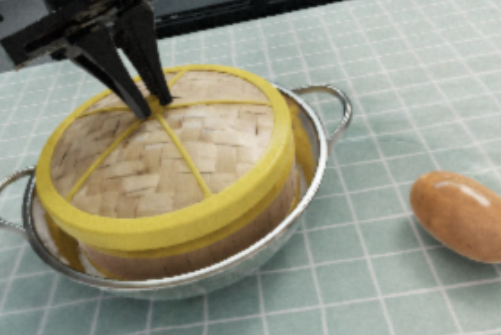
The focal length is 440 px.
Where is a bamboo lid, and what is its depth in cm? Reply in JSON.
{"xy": [160, 174], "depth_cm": 32.4}
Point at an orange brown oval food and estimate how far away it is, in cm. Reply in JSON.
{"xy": [455, 223], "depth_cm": 33.7}
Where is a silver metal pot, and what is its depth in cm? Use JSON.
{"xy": [308, 137], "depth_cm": 42.8}
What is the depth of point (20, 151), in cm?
58.1
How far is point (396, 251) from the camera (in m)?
0.380
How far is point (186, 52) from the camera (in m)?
0.698
